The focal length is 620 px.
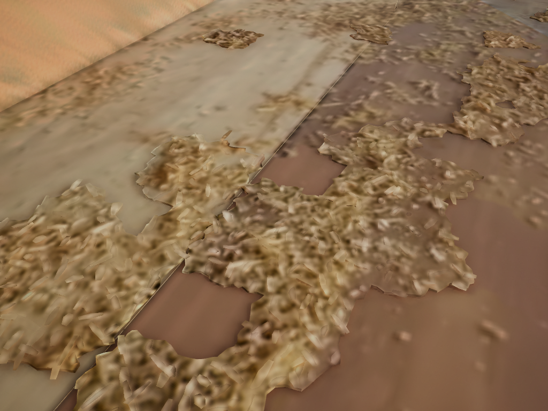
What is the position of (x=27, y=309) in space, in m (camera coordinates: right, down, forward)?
(-0.070, 0.030, 0.176)

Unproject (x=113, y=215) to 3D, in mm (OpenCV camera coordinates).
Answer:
(-56, 4, 215)

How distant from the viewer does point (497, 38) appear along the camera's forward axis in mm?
385

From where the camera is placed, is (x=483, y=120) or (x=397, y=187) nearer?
(x=397, y=187)

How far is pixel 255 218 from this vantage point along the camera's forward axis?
21.5 cm

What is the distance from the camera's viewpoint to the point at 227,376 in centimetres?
15.8

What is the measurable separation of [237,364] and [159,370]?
0.02 metres

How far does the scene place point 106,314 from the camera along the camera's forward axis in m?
0.17

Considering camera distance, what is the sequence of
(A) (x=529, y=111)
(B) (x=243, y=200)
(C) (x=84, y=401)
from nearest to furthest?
(C) (x=84, y=401) → (B) (x=243, y=200) → (A) (x=529, y=111)

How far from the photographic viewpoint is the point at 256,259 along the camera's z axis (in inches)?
7.79

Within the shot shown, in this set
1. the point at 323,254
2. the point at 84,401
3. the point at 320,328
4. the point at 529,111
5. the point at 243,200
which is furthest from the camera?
the point at 529,111

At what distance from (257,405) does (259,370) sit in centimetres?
1.1

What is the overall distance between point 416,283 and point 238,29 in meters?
0.24

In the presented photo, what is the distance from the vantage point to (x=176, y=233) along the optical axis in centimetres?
20.8

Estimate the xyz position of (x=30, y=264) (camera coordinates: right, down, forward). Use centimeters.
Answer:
(-7.6, 1.8, 19.1)

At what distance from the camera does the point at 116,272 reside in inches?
7.48

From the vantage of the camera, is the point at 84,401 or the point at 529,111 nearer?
the point at 84,401

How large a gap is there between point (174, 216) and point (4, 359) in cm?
7.5

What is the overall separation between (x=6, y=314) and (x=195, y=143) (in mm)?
112

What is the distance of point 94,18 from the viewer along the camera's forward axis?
1.053ft

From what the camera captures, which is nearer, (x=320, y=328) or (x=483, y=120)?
(x=320, y=328)

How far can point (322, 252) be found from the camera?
0.20m

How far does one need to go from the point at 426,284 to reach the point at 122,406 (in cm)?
9.7
